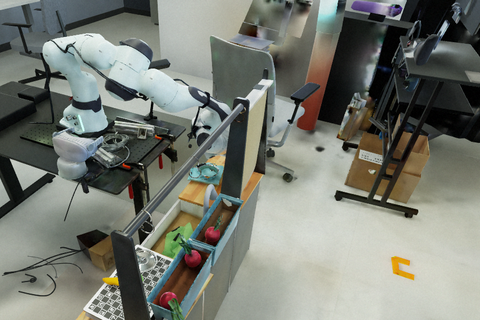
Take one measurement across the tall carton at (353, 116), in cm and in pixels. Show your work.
Actual span: about 39.1 cm
Endpoints: (342, 140), (361, 99)
Span in pixels = sqrt((361 - 342)^2 + (140 - 99)^2) = 45 px
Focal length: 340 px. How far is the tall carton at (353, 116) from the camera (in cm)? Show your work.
Depth = focal length * actual span / span in pixels = 340 * 39.1 / 45 = 295.4 cm
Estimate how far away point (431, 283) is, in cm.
193.7
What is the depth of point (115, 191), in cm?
135.9
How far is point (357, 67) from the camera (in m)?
2.953
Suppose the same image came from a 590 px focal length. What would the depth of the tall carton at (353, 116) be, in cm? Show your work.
Depth = focal length * actual span / span in pixels = 590 * 39.1 / 45 = 512.6 cm
